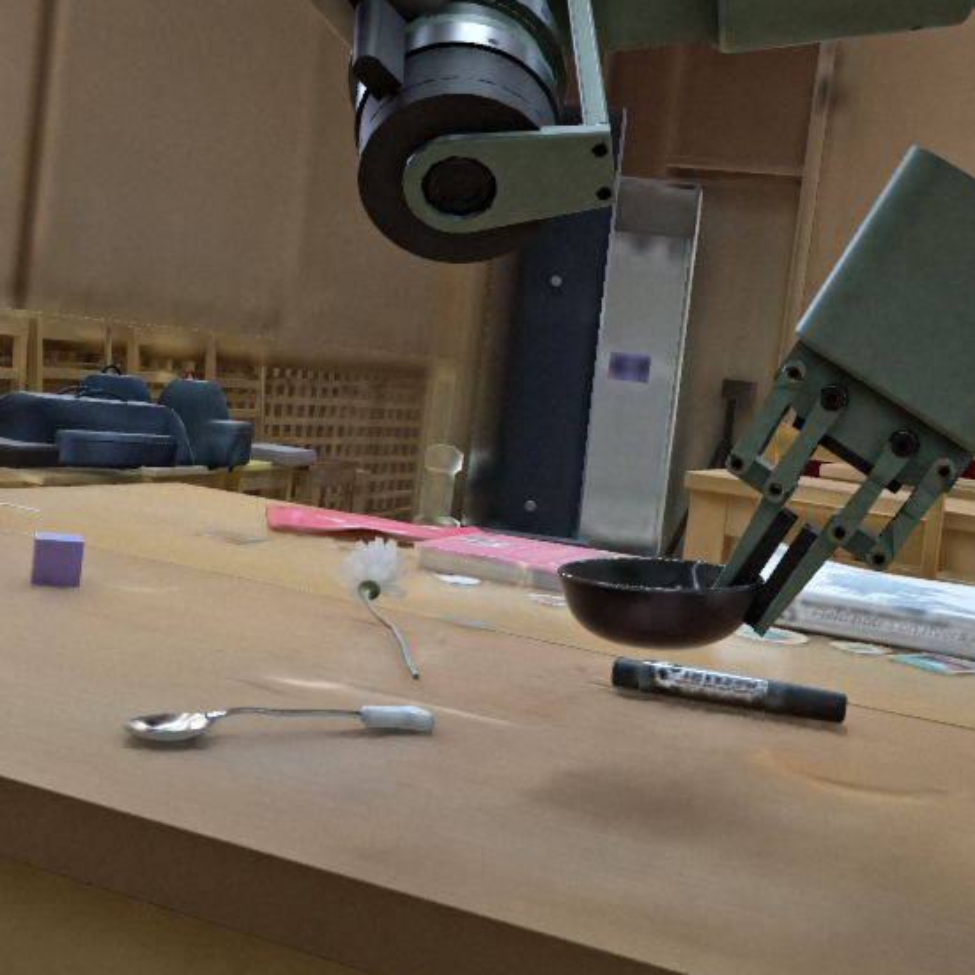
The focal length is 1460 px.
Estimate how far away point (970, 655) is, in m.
1.080
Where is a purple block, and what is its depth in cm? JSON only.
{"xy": [50, 558], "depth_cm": 92.4}
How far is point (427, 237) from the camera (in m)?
0.486
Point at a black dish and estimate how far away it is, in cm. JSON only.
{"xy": [604, 591], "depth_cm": 61.5}
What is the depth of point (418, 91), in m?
0.455
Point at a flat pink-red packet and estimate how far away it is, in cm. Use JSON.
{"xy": [351, 526], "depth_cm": 133.4}
